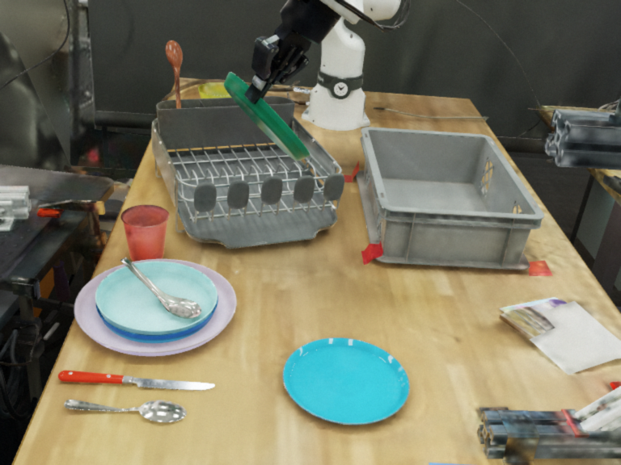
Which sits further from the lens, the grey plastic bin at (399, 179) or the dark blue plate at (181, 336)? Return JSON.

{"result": "grey plastic bin"}

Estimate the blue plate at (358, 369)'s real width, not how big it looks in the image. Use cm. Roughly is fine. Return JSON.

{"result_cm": 18}

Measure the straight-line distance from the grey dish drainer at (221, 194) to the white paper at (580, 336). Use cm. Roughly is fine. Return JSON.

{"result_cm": 72}

